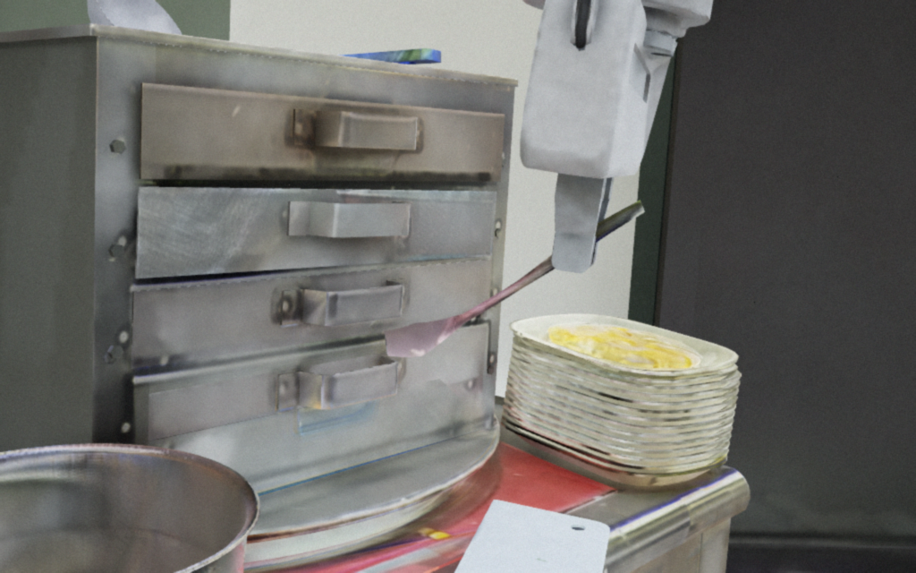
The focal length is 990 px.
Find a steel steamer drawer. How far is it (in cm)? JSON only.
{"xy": [179, 142], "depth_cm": 56.5}
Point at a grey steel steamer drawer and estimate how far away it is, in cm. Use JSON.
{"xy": [457, 226], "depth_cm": 75.8}
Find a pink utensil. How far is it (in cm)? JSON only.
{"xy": [408, 339], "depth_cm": 50.3}
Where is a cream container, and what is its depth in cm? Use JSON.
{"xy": [713, 378], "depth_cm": 77.8}
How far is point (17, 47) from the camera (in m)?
0.587
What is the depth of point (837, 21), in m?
2.137
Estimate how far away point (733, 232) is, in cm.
217.5
